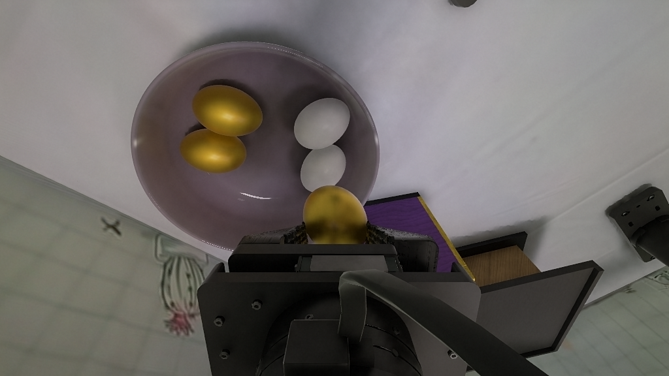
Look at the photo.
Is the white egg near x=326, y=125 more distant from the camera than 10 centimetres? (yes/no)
Yes

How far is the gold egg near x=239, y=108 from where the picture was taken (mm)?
236 millimetres

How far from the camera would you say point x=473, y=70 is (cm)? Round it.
29 centimetres

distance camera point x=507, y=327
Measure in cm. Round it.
41 centimetres

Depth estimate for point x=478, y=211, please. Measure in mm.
408 millimetres

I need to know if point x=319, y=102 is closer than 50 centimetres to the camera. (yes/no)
Yes

